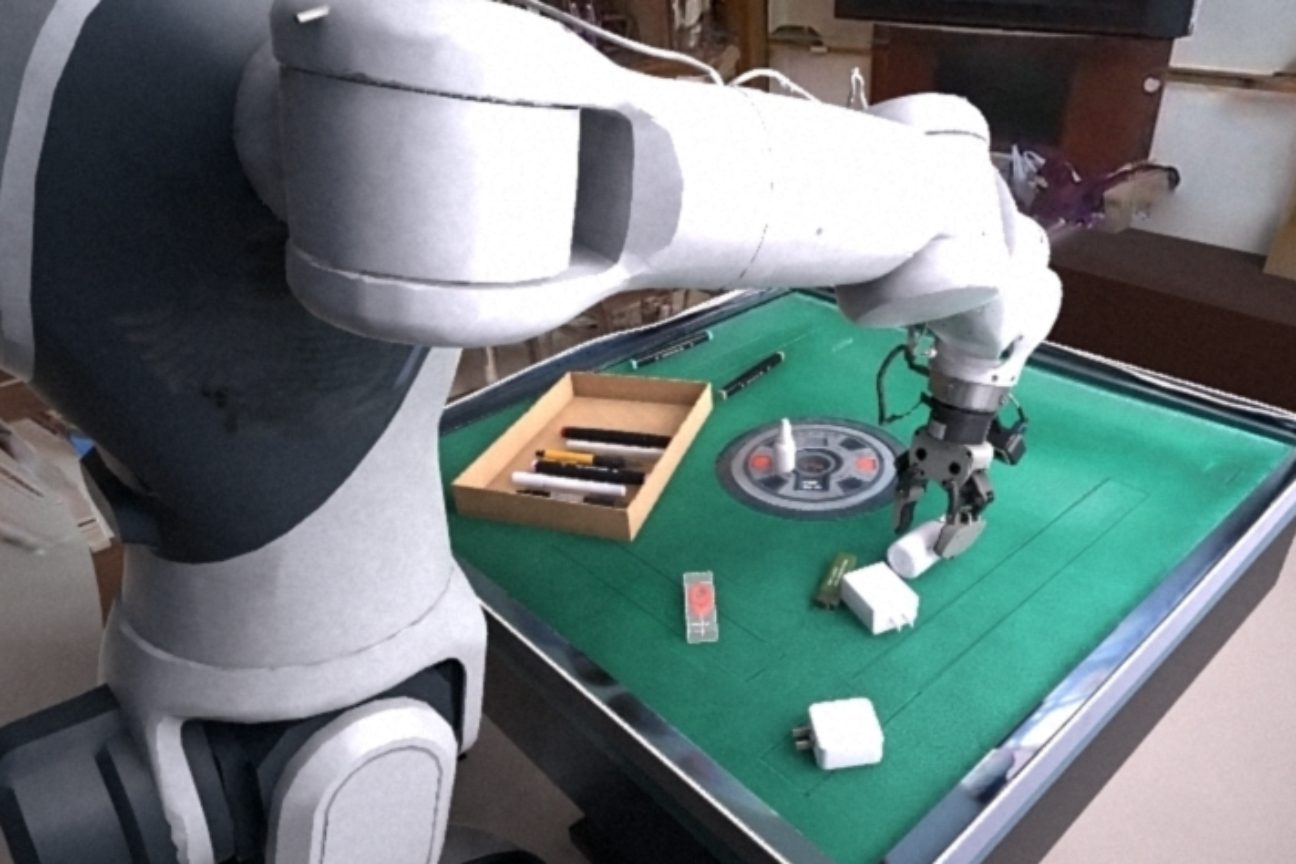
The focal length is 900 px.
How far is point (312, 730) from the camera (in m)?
0.621
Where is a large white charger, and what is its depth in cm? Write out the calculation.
Position in the image: (879, 586)
Edge pixels: (855, 570), (903, 624)
Apparent size = √((903 − 855)² + (624 − 570)²) = 72 px
True size ≈ 6.8 cm
Depth = focal length × true size ÷ apparent size = 900 × 6.8 ÷ 72 = 85.0 cm
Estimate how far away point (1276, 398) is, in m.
2.381
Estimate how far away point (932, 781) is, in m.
0.695
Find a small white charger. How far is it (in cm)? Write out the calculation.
Position in the image: (855, 742)
Edge pixels: (811, 738), (880, 728)
Apparent size = √((880 − 811)² + (738 − 728)²) = 70 px
True size ≈ 5.5 cm
Depth = focal length × true size ÷ apparent size = 900 × 5.5 ÷ 70 = 70.7 cm
